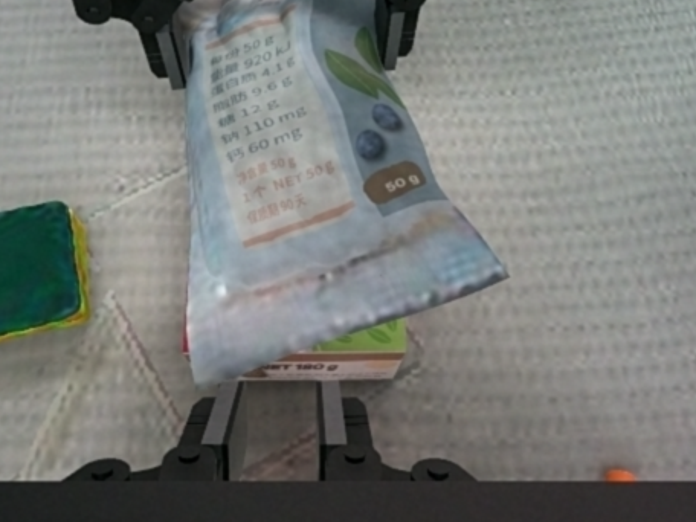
**Question:** Find the depth of the spot at pixel [464, 138]. [centimetres] Answer in JSON.
**Answer:** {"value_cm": 40.8}

**Question:** Find the depth of the spot at pixel [676, 93]. [centimetres] Answer in JSON.
**Answer:** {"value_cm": 42.9}

**Question:** Find the depth of the spot at pixel [214, 83]. [centimetres] Answer in JSON.
**Answer:** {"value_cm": 26.3}

